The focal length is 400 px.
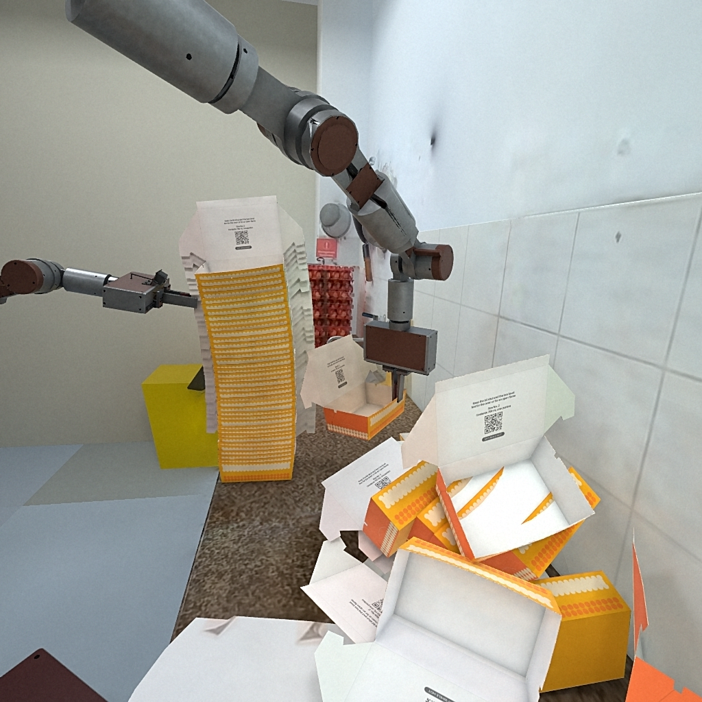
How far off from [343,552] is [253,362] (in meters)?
0.409

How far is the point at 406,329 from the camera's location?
82.0 centimetres

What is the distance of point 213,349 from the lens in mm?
825

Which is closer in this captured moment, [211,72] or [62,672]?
[211,72]

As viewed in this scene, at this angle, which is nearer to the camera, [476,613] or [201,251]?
[476,613]

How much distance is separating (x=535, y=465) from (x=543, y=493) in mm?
43

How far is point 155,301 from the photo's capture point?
2.837 feet

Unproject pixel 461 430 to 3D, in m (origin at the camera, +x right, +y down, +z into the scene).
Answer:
(0.143, 0.103, 0.520)

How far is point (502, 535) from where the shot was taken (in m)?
0.520

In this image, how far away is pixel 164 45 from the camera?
363 millimetres

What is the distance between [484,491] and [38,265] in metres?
0.905

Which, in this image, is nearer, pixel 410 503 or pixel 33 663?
pixel 410 503

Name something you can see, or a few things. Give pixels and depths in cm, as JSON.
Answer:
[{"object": "orange box", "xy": [640, 685], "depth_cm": 36.2}, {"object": "open box", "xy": [335, 390], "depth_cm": 89.5}, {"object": "grey rounded fixture", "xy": [331, 212], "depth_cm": 230.6}]

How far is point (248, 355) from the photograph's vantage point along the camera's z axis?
2.737 feet

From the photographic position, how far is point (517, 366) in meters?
0.514

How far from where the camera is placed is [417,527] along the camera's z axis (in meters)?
0.548

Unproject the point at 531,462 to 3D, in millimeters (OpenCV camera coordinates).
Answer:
(268, 165, 596)

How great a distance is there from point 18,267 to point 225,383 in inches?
17.33
